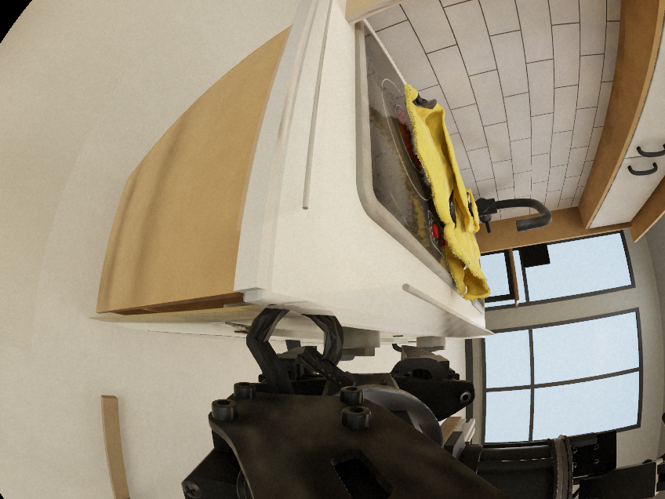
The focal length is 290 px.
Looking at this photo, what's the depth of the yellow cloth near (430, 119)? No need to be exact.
Around 0.25 m.

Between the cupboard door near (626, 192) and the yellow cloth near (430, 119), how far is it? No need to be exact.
Around 0.45 m.

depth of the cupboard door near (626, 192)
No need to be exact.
Around 0.32 m.

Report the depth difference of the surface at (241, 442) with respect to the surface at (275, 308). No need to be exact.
Around -0.04 m.

